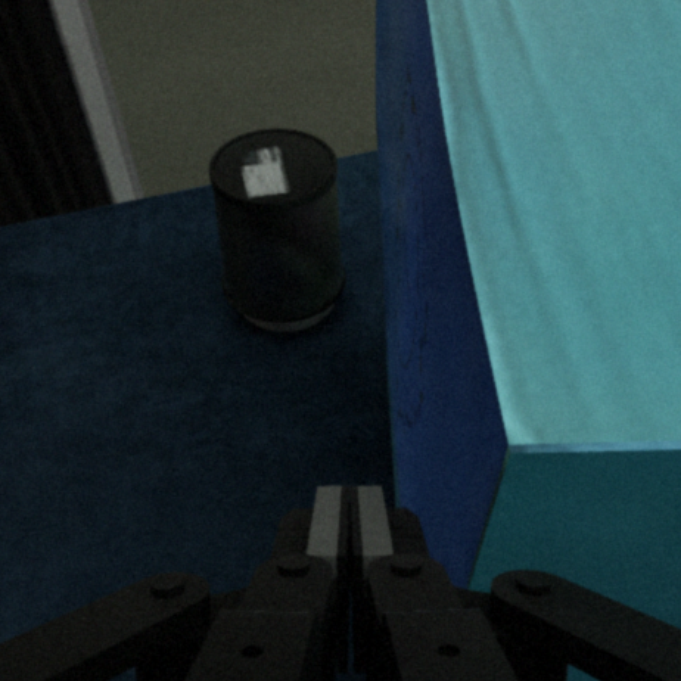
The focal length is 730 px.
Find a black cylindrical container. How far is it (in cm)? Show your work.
Position in the image: (266, 274)
Opposite edges: (270, 128), (285, 322)
Apparent size = sqrt((285 - 270)^2 + (322 - 128)^2) = 195 px
Physical size ≈ 12.5 cm
Distance from the camera = focal length * physical size / apparent size = 730 * 12.5 / 195 = 46.8 cm
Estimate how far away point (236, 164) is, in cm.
45.6
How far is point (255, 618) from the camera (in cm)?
8.9
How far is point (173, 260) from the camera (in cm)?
57.6
